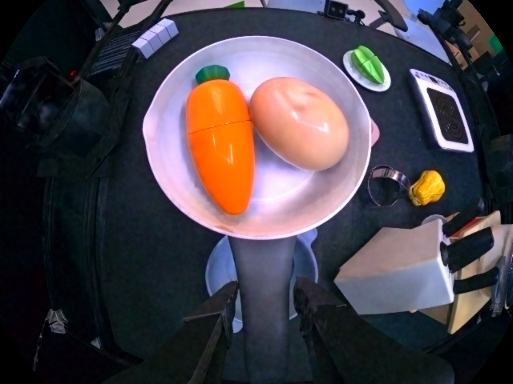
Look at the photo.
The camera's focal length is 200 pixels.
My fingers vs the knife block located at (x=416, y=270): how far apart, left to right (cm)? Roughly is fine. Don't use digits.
right by fourteen centimetres
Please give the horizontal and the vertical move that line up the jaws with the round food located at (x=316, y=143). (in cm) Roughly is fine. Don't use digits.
right by two centimetres, up by seven centimetres
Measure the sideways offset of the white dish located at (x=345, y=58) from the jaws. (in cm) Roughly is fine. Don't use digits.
right by fifteen centimetres
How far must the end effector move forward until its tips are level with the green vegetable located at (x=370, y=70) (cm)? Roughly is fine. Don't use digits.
twenty-one centimetres
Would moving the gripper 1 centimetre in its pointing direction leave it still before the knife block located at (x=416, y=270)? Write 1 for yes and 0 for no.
1
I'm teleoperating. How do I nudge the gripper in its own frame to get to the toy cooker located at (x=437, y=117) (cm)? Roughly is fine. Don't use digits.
right by thirty-two centimetres, up by fourteen centimetres, forward by eighteen centimetres
